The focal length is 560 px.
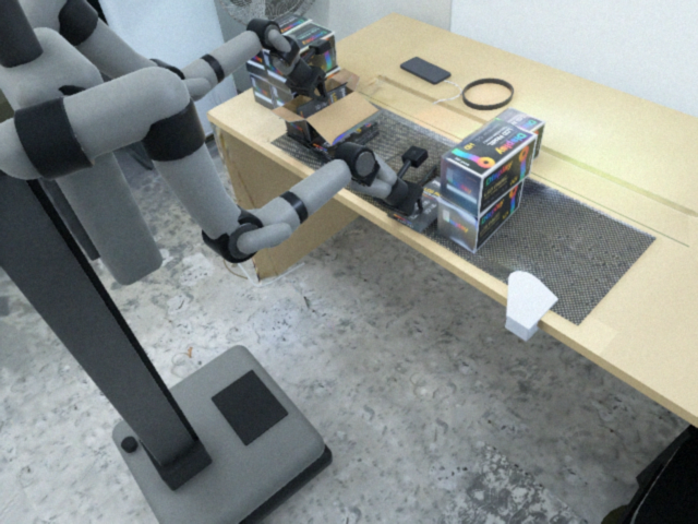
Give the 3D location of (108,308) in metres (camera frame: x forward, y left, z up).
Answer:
(1.078, 0.462, -0.089)

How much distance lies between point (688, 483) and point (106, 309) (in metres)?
1.233

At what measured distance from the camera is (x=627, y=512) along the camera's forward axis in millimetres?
1375

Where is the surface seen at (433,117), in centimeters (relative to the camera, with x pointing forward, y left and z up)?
(156.8, -23.6, 40.3)

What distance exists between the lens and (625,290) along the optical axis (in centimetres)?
110.6

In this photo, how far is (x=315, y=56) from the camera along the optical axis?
1.507 m

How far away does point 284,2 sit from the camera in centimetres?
223.9

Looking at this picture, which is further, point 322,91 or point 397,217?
point 322,91

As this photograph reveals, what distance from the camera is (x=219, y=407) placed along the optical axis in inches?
65.35

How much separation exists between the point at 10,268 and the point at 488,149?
2.875 ft

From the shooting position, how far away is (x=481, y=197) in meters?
1.095

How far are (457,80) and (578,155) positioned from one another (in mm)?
467

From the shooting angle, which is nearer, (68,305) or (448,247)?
(68,305)

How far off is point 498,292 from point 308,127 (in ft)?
2.144

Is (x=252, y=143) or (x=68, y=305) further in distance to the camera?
(x=252, y=143)

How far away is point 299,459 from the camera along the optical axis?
155.3 centimetres

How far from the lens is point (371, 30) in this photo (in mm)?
1946
